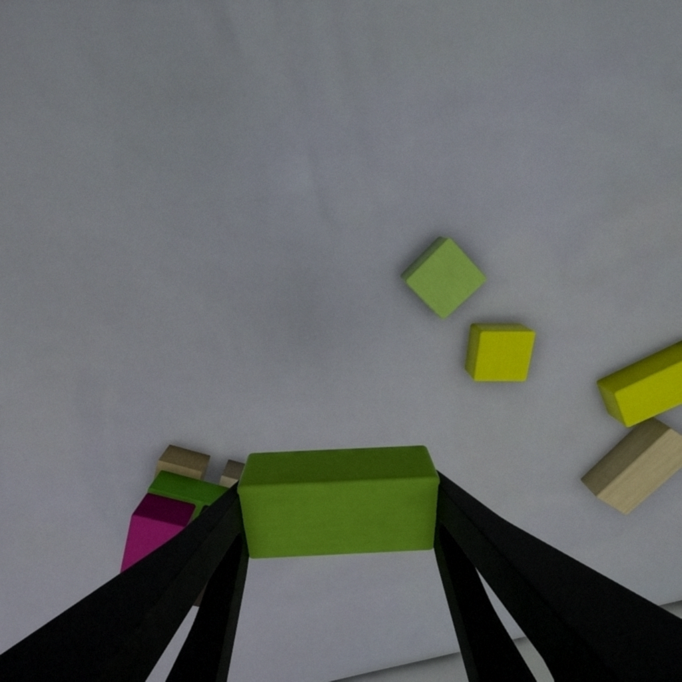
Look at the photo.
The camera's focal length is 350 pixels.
(1) Please report the distance between the lens and the plain wooden block @ (x=614, y=482).
(A) 20.7cm
(B) 75.3cm
(C) 143.4cm
(D) 39.5cm
Solution: A
(2) Please report the distance between the lens and the small light green block @ (x=437, y=284).
(A) 66.5cm
(B) 33.2cm
(C) 16.6cm
Solution: C
(3) Please report the distance between the lens and the small yellow block @ (x=511, y=360).
(A) 18.1cm
(B) 10.6cm
Solution: A
(4) Please report the distance between the lens and the long yellow block @ (x=639, y=390).
(A) 18.8cm
(B) 37.0cm
Solution: A
(5) Please report the distance between the lens and point (x=361, y=186).
(A) 2.0cm
(B) 8.3cm
(C) 4.1cm
(D) 16.7cm
Solution: D
